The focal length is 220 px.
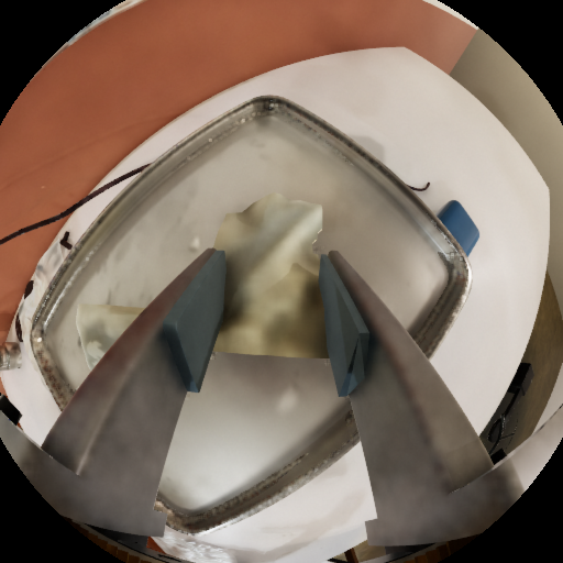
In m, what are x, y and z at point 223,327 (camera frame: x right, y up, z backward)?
(-0.019, -0.015, -0.071)

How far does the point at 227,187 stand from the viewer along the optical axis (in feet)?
0.47

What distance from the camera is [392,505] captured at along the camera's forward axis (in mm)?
18

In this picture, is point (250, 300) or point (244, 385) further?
point (244, 385)

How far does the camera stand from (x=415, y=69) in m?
0.36

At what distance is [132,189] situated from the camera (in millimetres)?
131

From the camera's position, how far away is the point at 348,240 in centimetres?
14.0

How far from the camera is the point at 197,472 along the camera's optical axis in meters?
0.11

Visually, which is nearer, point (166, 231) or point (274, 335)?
point (274, 335)

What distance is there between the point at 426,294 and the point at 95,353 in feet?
0.70

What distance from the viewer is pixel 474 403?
0.22 metres

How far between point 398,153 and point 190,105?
385 mm

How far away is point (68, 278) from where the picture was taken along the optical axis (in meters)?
0.12

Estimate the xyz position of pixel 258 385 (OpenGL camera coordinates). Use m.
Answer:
(-0.013, -0.062, -0.122)

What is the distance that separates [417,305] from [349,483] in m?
0.27

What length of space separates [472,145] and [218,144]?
21.98 inches

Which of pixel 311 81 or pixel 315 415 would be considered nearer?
pixel 315 415
